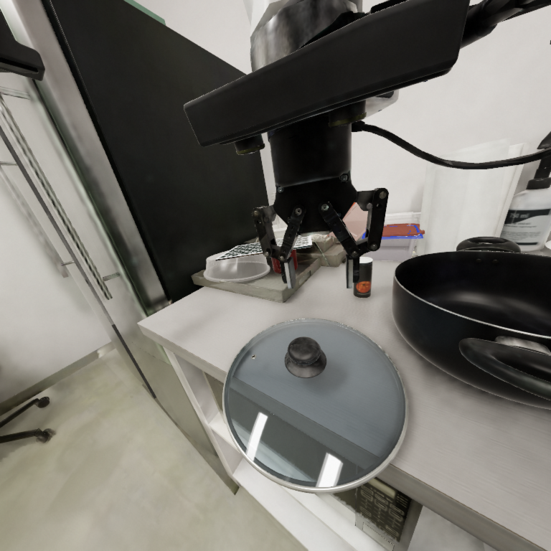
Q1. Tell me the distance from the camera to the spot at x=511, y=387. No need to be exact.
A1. 0.19 meters.

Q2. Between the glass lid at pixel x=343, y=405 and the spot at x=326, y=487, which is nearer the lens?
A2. The spot at x=326, y=487.

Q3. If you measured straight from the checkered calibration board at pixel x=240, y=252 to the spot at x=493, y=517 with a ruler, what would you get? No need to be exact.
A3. 0.61 meters.

